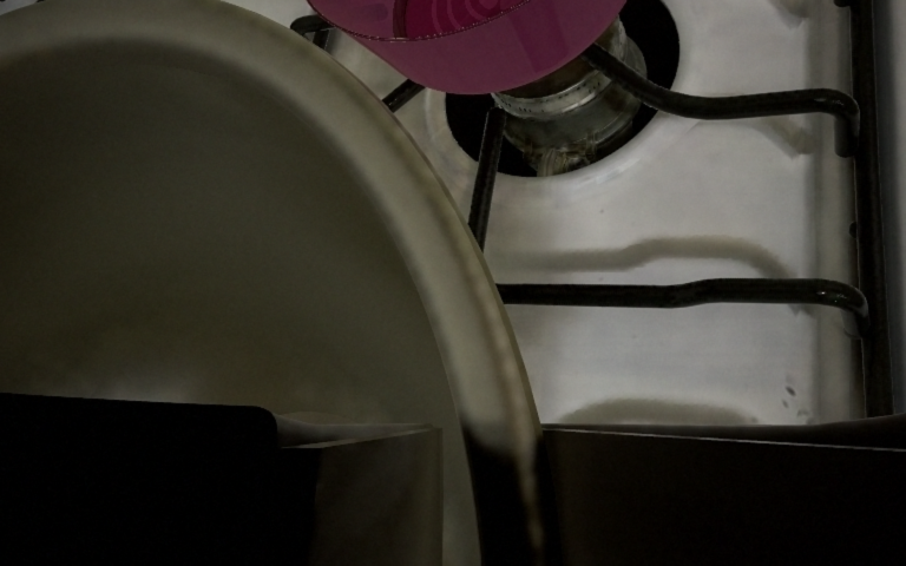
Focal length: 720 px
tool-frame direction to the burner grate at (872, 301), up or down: Down.
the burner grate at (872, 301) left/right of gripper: Right.
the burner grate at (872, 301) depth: 20cm.
